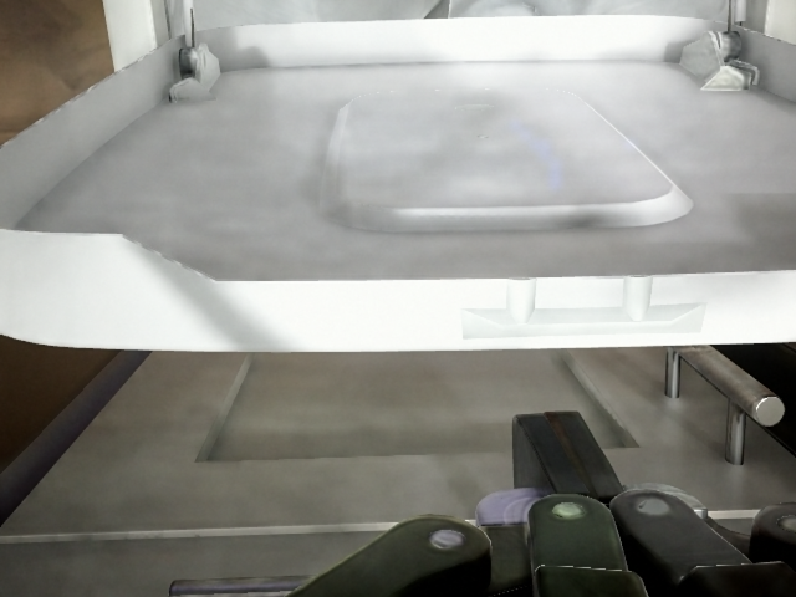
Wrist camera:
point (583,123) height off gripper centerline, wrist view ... 55 mm up
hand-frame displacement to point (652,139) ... 67 mm to the right; 50 mm up; 157 mm forward
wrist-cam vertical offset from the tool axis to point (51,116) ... 61 mm up
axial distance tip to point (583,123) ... 166 mm
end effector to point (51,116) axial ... 106 mm
